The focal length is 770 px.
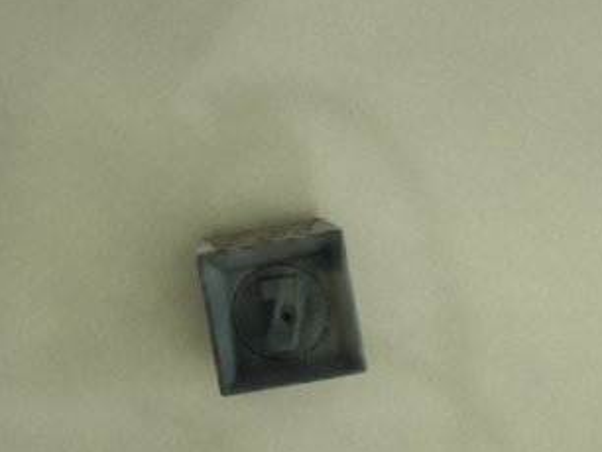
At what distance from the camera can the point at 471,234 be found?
350 millimetres

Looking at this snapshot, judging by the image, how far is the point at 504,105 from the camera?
1.139ft

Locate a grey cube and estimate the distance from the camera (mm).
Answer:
(278, 278), 289 mm

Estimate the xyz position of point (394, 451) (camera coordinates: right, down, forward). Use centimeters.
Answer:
(4.0, 10.0, 35.4)

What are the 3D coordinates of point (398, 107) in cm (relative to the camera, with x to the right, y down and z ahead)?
(4.1, -5.2, 34.2)

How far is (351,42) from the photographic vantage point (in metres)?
0.337

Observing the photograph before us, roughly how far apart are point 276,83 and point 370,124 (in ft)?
0.147

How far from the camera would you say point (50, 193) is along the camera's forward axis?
12.85 inches

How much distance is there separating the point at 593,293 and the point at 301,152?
14.2 centimetres

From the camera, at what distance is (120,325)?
335 mm

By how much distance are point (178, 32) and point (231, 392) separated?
153 mm

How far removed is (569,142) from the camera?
1.155 ft

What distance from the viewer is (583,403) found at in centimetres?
36.3

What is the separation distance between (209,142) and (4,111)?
0.090 meters

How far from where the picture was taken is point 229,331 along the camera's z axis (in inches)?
11.38
